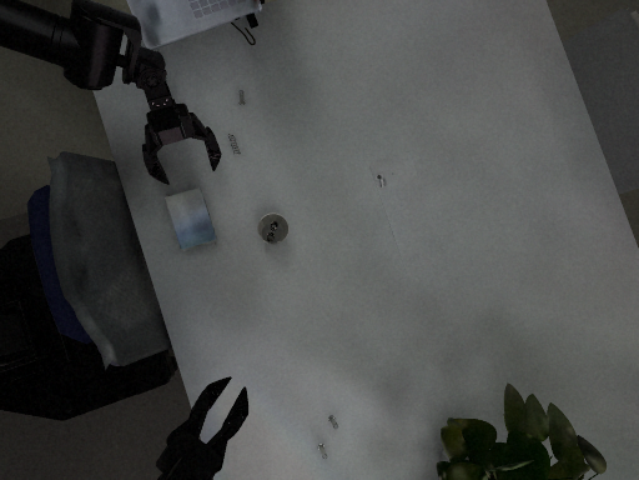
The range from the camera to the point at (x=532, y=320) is 43.4 inches.
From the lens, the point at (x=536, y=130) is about 45.6 inches away.
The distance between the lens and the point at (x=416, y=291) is 42.1 inches.
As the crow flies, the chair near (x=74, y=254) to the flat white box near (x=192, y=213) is 9.8 inches.
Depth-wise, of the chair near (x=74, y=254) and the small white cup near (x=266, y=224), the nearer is the chair.
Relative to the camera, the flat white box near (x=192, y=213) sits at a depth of 38.6 inches.
